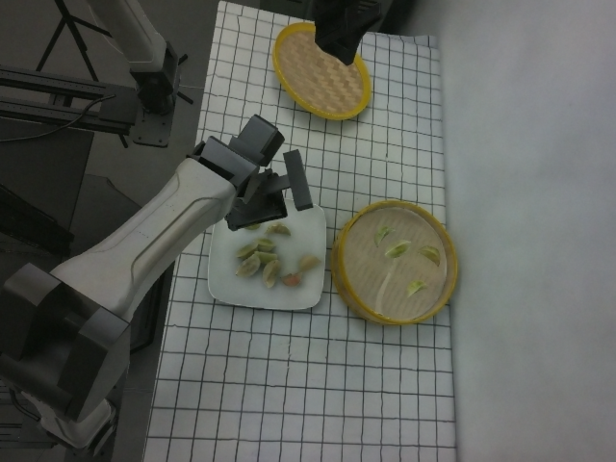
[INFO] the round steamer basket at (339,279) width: 26.9 cm
